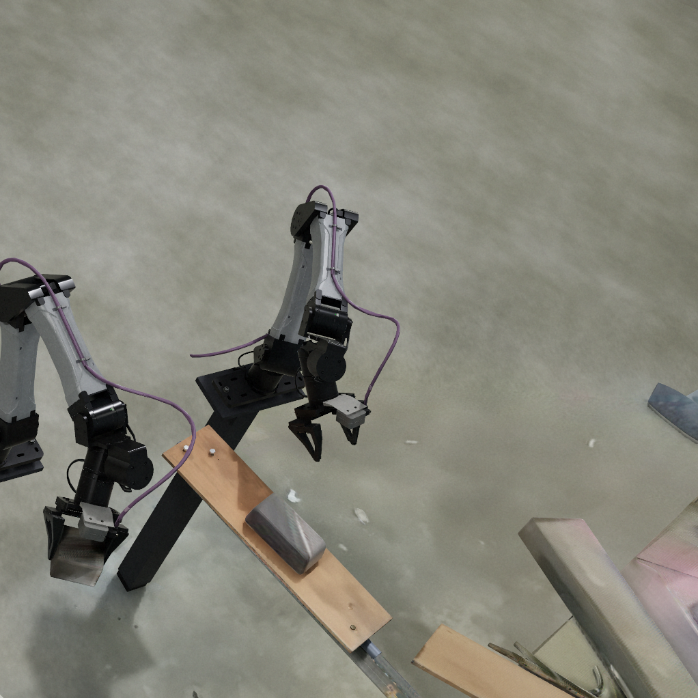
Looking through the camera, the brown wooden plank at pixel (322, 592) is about 12.0 ft away.
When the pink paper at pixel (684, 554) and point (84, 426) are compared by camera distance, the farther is the pink paper at pixel (684, 554).
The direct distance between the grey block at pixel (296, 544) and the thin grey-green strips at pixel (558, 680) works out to 1.8 ft.
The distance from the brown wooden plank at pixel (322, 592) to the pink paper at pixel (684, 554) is 2.8 ft.
